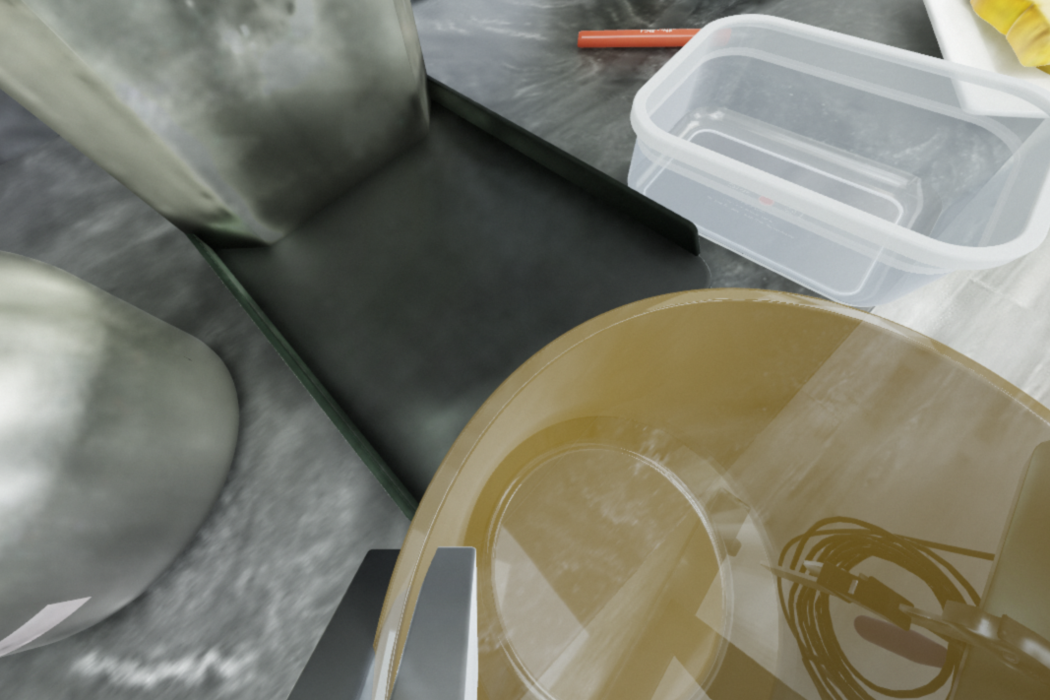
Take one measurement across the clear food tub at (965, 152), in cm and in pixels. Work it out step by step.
True size ~ 14.5 cm
Edges: (814, 291), (877, 42)
Size in pixels = sqrt((877 - 814)**2 + (291 - 42)**2) = 257 px
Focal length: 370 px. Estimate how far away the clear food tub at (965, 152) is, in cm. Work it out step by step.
Distance = focal length * true size / size in pixels = 370 * 14.5 / 257 = 20.9 cm
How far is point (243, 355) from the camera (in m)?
0.233
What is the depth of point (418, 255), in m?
0.239
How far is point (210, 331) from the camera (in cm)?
24.4
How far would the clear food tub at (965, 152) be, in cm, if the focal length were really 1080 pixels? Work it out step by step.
Distance = focal length * true size / size in pixels = 1080 * 14.5 / 257 = 60.9 cm
